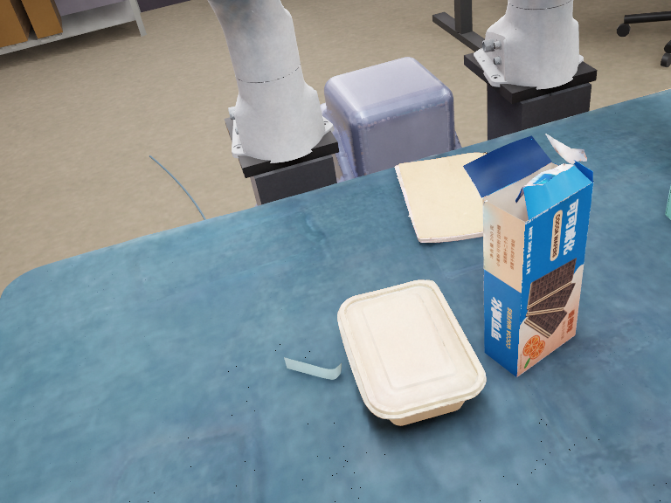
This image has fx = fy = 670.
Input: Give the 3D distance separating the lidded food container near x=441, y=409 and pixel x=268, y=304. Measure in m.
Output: 0.290 m
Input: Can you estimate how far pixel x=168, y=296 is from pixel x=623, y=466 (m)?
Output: 0.601 m
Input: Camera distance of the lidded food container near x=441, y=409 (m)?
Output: 0.699 m
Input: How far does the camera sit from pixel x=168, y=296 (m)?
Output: 0.931 m
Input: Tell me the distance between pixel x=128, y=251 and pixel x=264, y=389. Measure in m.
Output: 0.379 m
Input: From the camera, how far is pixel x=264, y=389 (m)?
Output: 0.776 m
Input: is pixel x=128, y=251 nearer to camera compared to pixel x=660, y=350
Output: no
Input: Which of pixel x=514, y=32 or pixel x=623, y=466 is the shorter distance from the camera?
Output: pixel x=623, y=466
